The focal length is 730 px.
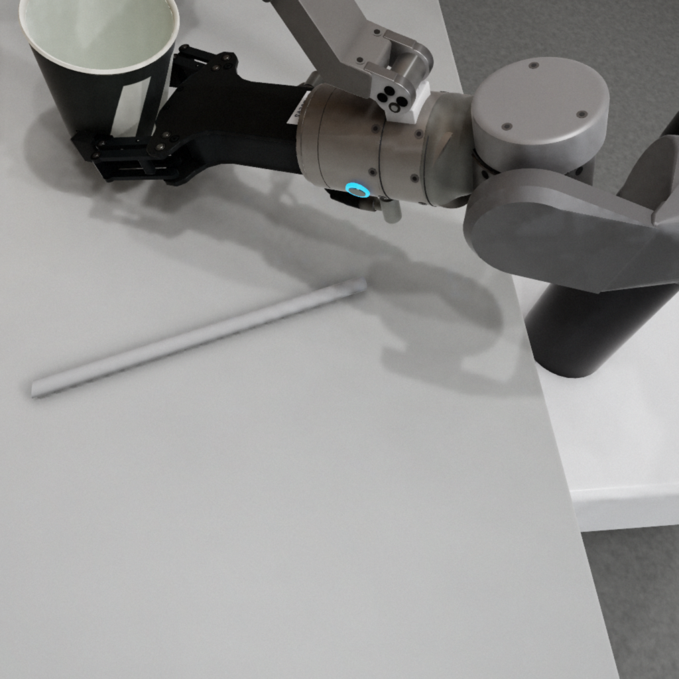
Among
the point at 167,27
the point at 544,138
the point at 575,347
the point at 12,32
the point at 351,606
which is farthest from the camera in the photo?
the point at 575,347

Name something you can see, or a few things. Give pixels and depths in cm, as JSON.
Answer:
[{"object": "white straw", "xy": [56, 380], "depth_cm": 40.0}]

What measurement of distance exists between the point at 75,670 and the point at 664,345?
99.0 centimetres

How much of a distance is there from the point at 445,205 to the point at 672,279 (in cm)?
11.6

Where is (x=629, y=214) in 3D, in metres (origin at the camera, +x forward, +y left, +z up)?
(0.310, -0.124, 0.053)

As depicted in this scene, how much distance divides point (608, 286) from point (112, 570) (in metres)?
0.283

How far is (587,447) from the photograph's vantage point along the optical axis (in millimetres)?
992

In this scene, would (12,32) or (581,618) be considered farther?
(12,32)

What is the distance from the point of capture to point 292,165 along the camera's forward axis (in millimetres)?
402

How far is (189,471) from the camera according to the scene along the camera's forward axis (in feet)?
1.303

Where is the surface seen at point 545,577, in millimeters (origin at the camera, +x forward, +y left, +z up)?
(402, -114, -132)

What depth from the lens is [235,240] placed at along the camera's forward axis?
0.478 m

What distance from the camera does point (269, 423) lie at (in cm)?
41.9

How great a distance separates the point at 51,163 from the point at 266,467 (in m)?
0.253

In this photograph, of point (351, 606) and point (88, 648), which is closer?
point (88, 648)

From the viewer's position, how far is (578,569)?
0.408 metres

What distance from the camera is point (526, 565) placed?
40.4 centimetres

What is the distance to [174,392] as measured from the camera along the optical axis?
0.418 meters
